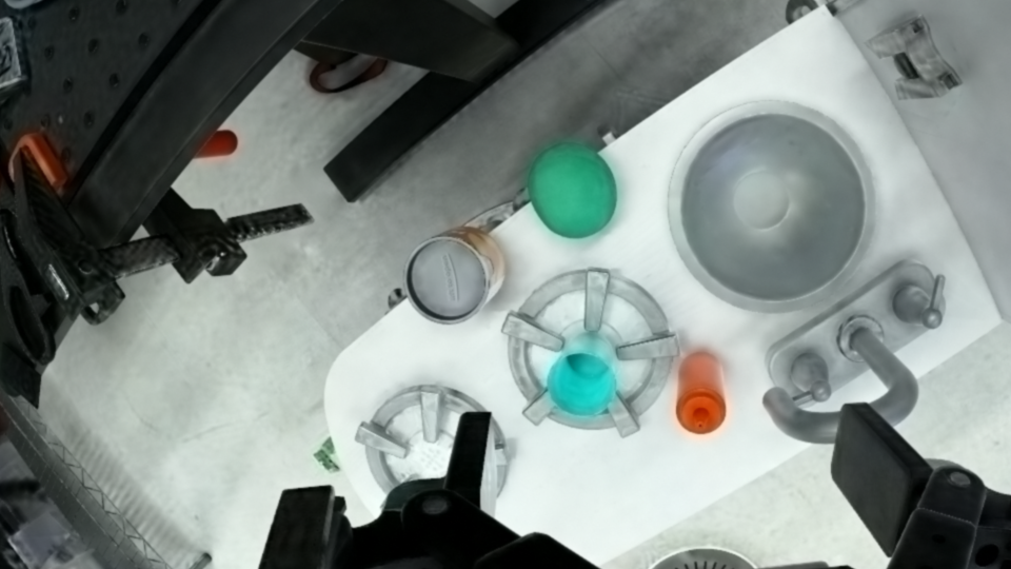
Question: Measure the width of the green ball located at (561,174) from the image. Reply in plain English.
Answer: The green ball located at (561,174): about 6.1 cm.

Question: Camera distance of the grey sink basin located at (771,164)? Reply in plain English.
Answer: Roughly 53.0 cm from the viewpoint.

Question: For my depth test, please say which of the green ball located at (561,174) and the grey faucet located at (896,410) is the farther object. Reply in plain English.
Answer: Looks like the green ball.

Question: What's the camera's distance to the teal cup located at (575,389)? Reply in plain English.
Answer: 50.7 cm, roughly.

